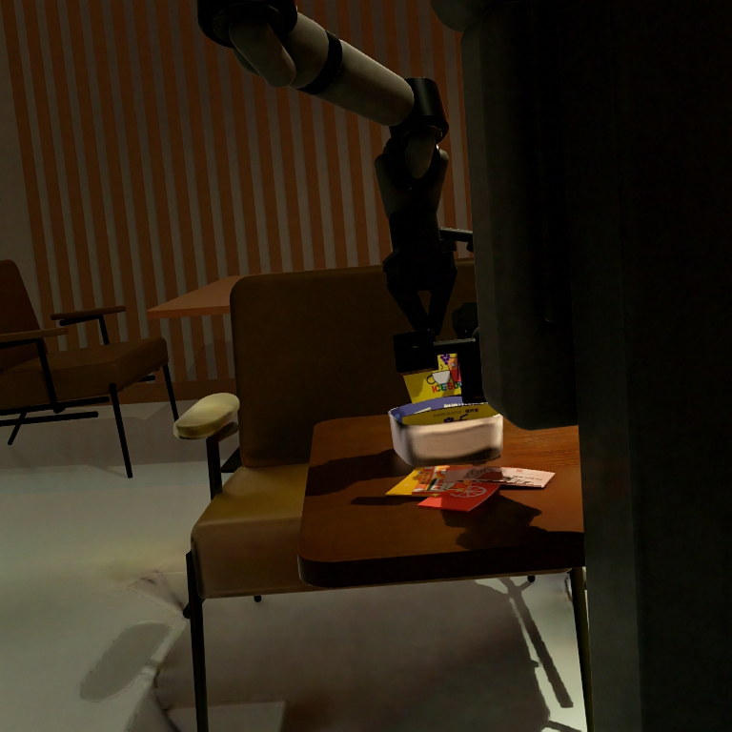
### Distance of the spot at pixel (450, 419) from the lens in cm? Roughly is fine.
126 centimetres

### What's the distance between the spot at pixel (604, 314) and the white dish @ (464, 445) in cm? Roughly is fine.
63 centimetres

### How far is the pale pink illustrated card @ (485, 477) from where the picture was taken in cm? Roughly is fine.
116 centimetres

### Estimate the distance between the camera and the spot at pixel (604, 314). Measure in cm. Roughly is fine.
63 centimetres

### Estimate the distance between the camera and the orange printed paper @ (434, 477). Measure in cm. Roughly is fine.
118 centimetres

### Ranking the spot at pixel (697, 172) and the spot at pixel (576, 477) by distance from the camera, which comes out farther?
the spot at pixel (576, 477)

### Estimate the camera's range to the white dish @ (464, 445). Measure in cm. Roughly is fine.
125 centimetres

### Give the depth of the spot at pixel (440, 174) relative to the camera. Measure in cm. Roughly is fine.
123 centimetres

